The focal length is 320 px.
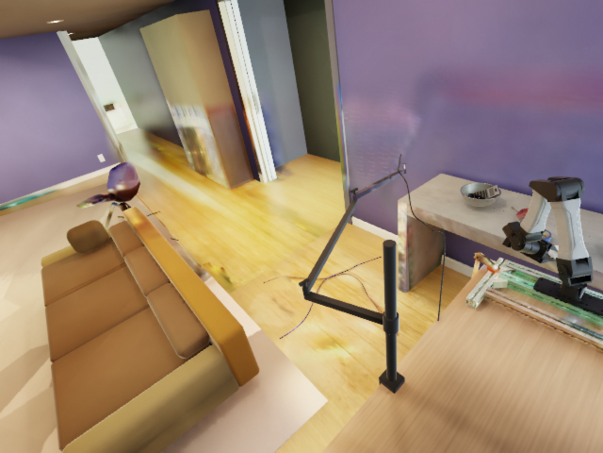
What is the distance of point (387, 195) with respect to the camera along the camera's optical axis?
2624mm

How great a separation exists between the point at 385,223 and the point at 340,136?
84.5 centimetres

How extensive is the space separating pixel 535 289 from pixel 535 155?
34.34 inches

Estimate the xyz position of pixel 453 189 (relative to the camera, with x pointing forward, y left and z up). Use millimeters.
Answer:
(1941, -927, 227)

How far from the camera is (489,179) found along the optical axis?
6.259ft

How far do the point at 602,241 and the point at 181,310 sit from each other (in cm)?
210.3

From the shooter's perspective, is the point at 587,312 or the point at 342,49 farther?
the point at 342,49

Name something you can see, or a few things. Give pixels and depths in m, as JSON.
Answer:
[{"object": "sofa", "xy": [149, 384], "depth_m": 1.596}, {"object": "metal bowl", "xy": [480, 203], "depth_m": 1.685}]

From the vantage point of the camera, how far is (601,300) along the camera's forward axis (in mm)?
1060

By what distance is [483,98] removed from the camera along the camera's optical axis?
172.8cm

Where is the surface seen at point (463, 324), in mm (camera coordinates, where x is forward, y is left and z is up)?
(1128, -572, -345)

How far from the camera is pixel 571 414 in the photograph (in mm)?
848

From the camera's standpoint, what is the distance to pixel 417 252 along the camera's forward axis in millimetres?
2192

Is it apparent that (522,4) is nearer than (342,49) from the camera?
Yes

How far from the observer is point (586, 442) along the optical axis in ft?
2.61

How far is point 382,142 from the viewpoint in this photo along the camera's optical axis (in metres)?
2.41

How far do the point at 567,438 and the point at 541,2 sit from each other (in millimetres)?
1648

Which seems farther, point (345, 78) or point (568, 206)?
point (345, 78)
